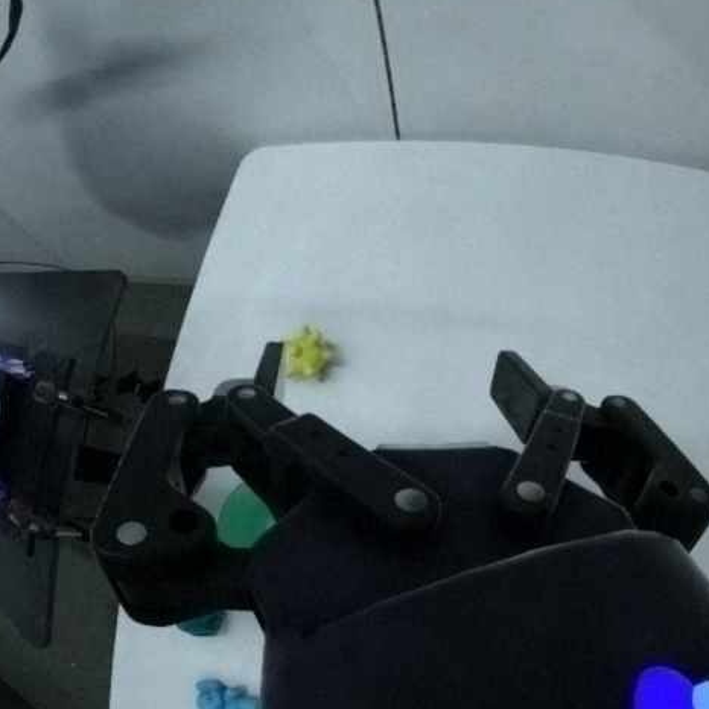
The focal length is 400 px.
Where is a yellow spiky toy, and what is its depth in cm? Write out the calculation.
Position in the image: (309, 353)
Opposite edges: (293, 339), (319, 379)
Apparent size = √((319 - 293)² + (379 - 339)²) = 48 px
Real size ≈ 6.4 cm
Depth = focal length · real size / apparent size = 400 · 6.4 / 48 = 53.3 cm
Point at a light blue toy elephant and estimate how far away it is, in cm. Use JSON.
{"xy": [239, 708], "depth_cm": 31.4}
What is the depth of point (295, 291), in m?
0.605
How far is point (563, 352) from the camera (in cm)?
47.1
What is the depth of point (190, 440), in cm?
10.0
